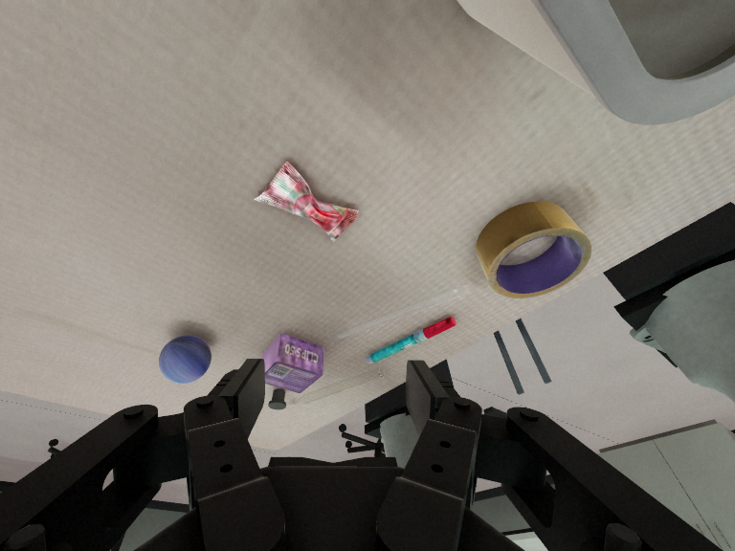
Q: depth of the clear tube at x=335, y=387
A: roughly 0.544 metres
Q: What's the distance to the tan tape roll at x=555, y=219 from the camera position?
A: roughly 0.301 metres
Q: Could you estimate how much farther the teal marker at x=404, y=342 is from the camera than the red candy packet at x=294, y=191?
A: roughly 0.172 metres
Q: camera to the purple box at x=280, y=362 distance pls
A: roughly 0.420 metres
